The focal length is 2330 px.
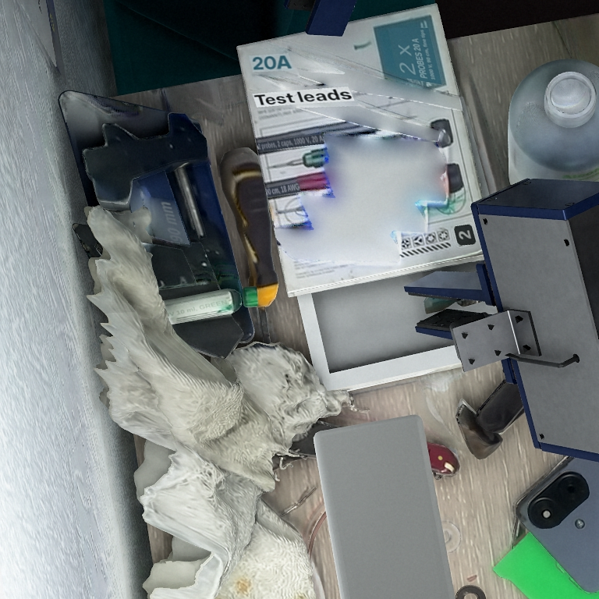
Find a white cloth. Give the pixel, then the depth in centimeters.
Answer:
(166, 396), 139.3 centimeters

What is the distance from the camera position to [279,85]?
1.503 m

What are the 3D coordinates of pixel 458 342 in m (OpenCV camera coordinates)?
(0.091, 0.025, 1.327)

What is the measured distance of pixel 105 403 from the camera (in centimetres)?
142.5

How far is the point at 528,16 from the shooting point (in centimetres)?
231.8

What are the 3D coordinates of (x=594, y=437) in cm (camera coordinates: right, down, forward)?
(16.6, 7.8, 131.1)

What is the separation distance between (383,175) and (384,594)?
2.265 ft

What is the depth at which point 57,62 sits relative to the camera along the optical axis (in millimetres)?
1536

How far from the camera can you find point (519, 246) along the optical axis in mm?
1301

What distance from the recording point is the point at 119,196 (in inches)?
57.83

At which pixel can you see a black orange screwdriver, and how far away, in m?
(249, 217), 1.479 m

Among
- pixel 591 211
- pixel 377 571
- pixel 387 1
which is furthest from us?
pixel 387 1

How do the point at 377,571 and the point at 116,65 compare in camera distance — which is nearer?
the point at 377,571

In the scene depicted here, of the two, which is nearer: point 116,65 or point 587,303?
point 587,303

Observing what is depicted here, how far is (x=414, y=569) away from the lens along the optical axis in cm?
82.0

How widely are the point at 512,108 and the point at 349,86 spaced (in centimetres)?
14.7

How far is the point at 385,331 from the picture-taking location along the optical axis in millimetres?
1479

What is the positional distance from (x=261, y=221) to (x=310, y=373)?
0.104 meters

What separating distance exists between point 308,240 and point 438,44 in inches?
6.11
